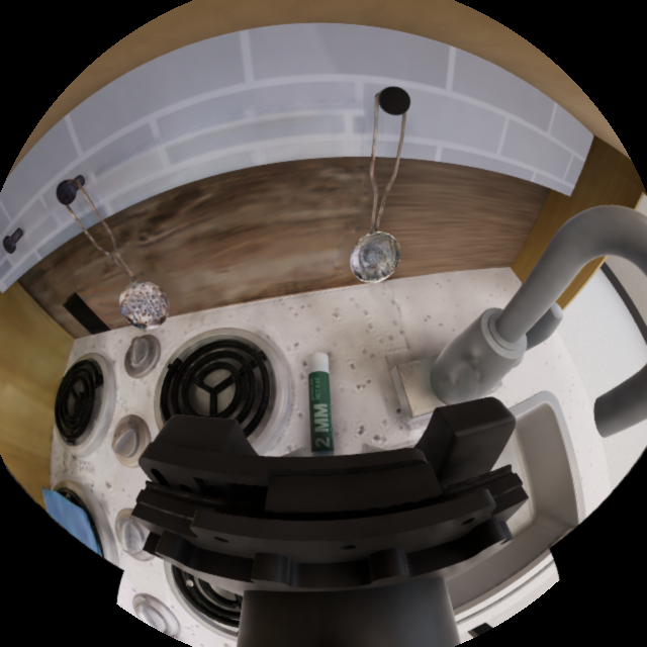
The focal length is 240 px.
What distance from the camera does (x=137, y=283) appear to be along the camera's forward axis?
15.1cm

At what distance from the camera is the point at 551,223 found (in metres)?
0.180

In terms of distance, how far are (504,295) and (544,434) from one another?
6.97 inches

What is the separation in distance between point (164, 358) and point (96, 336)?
15.5 centimetres

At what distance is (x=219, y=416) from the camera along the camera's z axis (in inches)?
6.38

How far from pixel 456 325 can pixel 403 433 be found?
0.412ft

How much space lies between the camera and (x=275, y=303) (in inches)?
9.69

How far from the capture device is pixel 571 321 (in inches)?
35.77

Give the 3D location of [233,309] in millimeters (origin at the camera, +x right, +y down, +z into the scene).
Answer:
(-96, -15, 244)

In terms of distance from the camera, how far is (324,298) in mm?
248

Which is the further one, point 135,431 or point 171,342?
point 171,342

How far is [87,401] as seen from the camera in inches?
6.40

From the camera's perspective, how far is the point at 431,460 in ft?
0.163

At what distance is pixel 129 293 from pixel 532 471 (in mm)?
454

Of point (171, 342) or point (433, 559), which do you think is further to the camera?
point (171, 342)

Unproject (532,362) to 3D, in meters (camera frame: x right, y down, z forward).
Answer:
(0.229, 0.043, 0.192)

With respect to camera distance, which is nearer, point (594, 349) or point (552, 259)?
point (552, 259)
